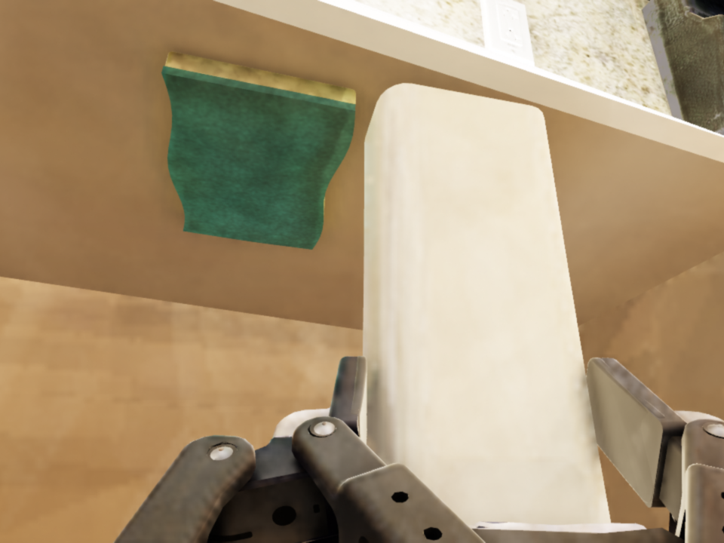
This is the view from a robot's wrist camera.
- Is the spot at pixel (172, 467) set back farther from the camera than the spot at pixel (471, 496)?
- no
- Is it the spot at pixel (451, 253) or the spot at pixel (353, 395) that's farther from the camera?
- the spot at pixel (451, 253)
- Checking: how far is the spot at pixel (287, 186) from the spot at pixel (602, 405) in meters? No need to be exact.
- 0.17 m
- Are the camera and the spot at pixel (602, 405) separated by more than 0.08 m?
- yes
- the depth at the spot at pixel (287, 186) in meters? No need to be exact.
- 0.26 m
